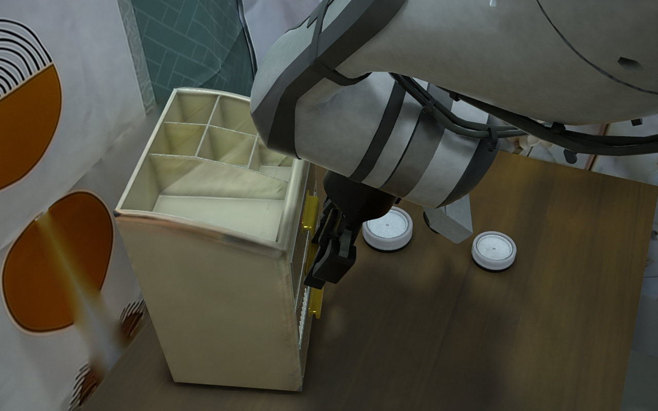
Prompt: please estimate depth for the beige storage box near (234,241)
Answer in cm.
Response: 57.4 cm.

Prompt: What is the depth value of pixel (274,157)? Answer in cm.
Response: 68.9 cm.

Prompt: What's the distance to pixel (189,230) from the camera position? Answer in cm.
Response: 57.0 cm.

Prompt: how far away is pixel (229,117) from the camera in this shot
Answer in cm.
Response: 72.5 cm.

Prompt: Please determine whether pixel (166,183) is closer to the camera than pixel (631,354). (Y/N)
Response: Y.

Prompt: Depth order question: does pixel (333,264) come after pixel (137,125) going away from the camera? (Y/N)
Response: N.

